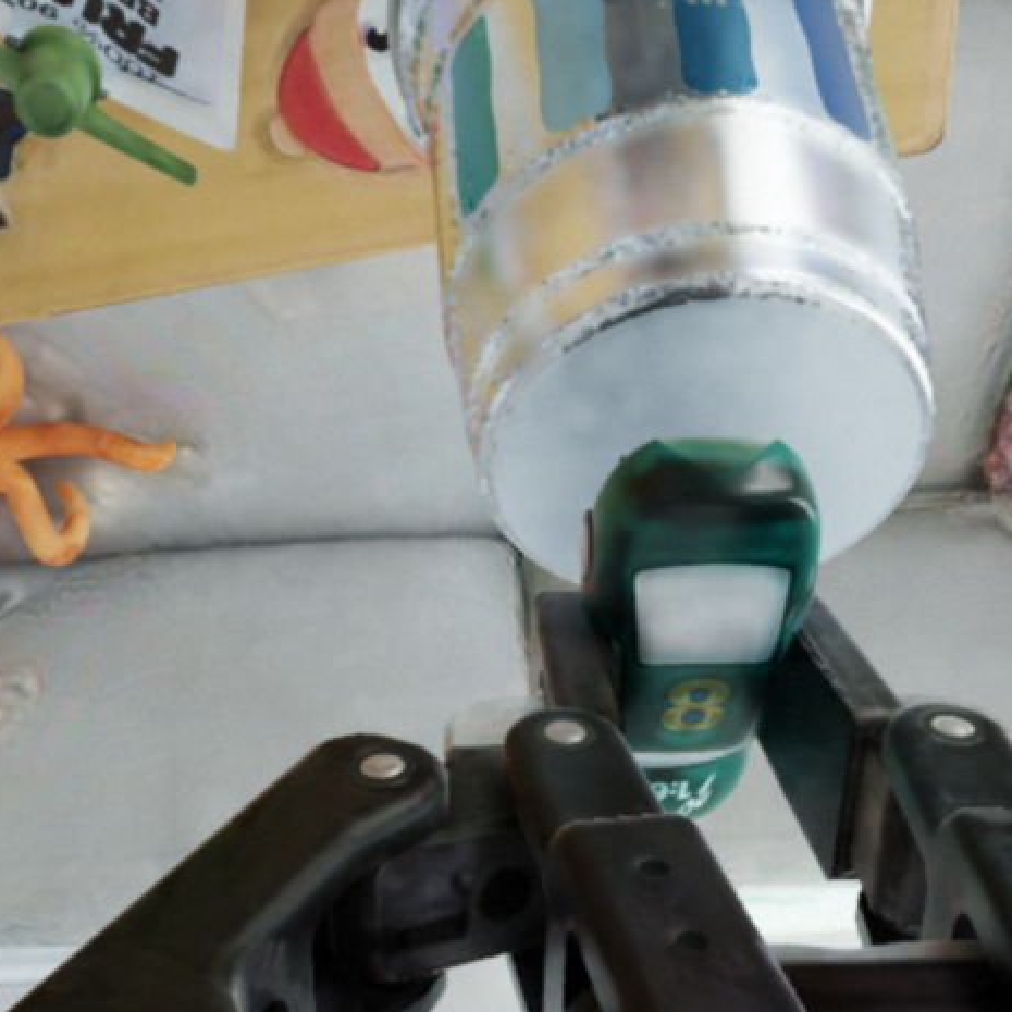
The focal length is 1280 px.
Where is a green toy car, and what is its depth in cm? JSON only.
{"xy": [695, 690], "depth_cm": 15.4}
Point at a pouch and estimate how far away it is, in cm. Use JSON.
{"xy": [55, 68], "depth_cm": 25.6}
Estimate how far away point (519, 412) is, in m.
0.175
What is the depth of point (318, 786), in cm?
11.6
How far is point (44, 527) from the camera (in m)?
1.091
